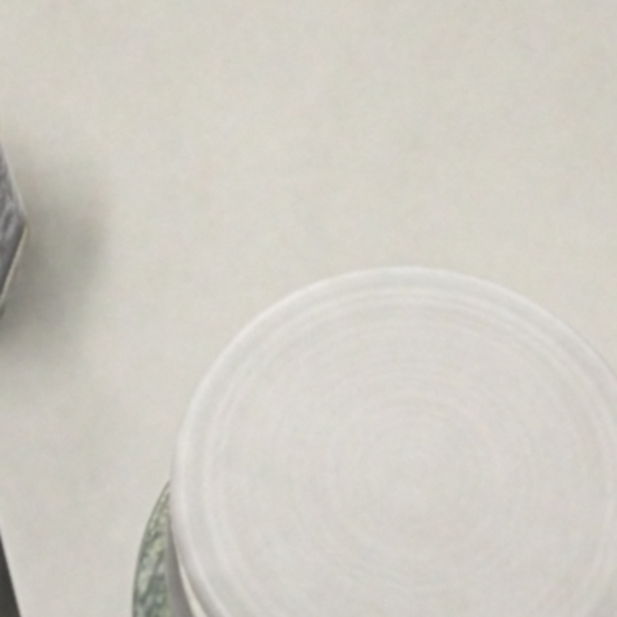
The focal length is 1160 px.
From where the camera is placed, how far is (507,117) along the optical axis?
0.337 metres

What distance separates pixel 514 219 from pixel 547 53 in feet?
0.203

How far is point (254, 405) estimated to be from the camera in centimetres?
9.3

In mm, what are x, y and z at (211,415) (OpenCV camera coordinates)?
(-8, 9, 93)

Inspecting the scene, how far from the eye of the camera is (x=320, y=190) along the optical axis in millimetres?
324

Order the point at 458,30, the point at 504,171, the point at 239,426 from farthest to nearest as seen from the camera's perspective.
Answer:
1. the point at 458,30
2. the point at 504,171
3. the point at 239,426

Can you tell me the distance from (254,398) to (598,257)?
23.6 cm

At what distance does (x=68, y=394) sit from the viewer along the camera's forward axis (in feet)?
0.964

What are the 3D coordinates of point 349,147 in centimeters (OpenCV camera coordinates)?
(1.2, -4.6, 33.1)

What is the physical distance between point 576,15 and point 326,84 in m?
0.082

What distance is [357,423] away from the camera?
92 mm

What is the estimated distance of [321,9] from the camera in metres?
0.357

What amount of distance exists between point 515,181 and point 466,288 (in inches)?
9.22

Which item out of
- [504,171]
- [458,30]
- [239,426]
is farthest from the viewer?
[458,30]

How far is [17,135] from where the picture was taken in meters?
0.334

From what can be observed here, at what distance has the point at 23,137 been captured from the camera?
33.3cm

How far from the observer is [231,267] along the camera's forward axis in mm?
312

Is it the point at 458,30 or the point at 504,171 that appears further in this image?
the point at 458,30

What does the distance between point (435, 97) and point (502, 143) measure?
25mm

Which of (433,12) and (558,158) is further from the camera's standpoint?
(433,12)

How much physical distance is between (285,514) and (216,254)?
0.749 ft

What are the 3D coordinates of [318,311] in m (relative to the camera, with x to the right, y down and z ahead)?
(0.001, 0.000, 0.097)

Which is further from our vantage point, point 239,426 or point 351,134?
point 351,134
